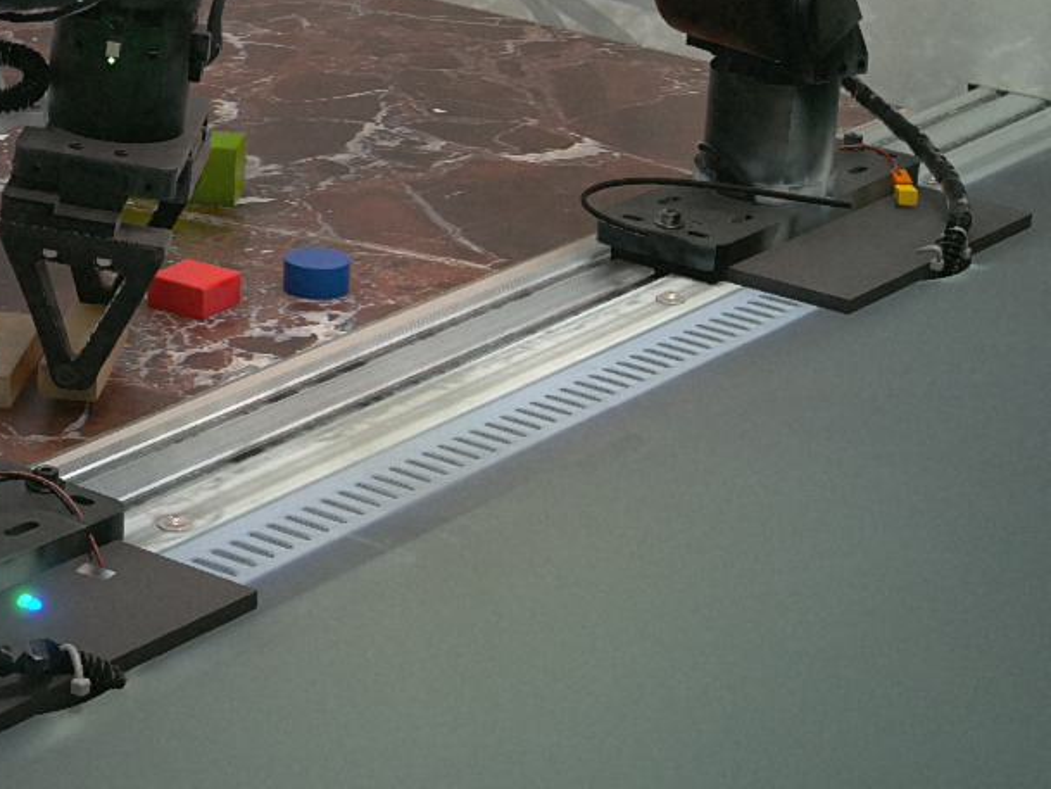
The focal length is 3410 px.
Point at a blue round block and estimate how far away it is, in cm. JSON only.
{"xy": [308, 282], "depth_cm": 152.6}
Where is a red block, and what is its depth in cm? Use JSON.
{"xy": [183, 296], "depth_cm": 149.6}
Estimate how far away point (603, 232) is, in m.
1.593
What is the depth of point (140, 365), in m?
1.439
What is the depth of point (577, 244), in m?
1.628
